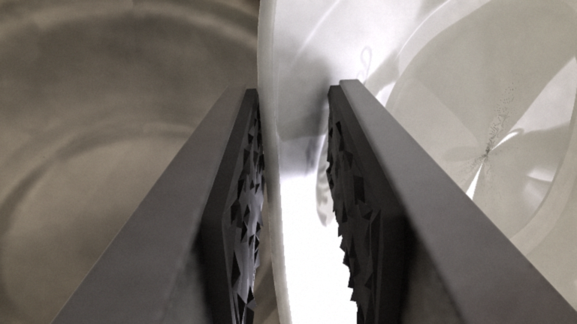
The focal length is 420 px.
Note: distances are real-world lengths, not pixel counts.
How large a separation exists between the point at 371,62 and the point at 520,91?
6.6cm

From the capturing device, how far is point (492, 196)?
0.489ft

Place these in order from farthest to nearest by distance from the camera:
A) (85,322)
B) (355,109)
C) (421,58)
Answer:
(421,58), (355,109), (85,322)

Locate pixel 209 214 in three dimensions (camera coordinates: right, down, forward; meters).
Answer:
(-0.007, 0.005, 0.040)

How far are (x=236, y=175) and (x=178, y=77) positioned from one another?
0.329 ft

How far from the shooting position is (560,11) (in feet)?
0.424

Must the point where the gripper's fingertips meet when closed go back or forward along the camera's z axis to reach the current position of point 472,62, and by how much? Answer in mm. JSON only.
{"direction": "forward", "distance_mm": 31}

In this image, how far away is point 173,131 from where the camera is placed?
5.76 inches

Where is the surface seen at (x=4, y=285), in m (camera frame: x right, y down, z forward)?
(-0.094, 0.041, 0.139)

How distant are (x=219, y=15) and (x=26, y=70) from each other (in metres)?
0.059

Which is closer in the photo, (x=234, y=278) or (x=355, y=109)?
(x=234, y=278)

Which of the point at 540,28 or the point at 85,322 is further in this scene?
the point at 540,28

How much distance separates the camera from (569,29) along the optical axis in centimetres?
13.4

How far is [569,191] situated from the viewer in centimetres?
16.7

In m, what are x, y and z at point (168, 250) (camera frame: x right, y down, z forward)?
(-0.010, 0.007, 0.034)

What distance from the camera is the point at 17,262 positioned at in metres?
0.139

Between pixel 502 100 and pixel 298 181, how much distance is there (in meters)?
0.083

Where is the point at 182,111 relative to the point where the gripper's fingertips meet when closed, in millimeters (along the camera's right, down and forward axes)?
(-38, -12, 55)

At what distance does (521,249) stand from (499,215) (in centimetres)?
2.4

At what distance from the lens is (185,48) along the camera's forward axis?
0.138 metres

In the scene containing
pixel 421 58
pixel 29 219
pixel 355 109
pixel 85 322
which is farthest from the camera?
pixel 29 219

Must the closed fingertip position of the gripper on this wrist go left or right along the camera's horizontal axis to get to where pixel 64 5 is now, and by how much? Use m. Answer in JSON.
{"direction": "left", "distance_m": 0.064}

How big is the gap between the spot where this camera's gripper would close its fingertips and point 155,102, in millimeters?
69

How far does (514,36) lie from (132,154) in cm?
12.6

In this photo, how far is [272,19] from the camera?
0.218 feet

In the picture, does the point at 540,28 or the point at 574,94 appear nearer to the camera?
the point at 540,28

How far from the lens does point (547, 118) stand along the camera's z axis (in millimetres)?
147
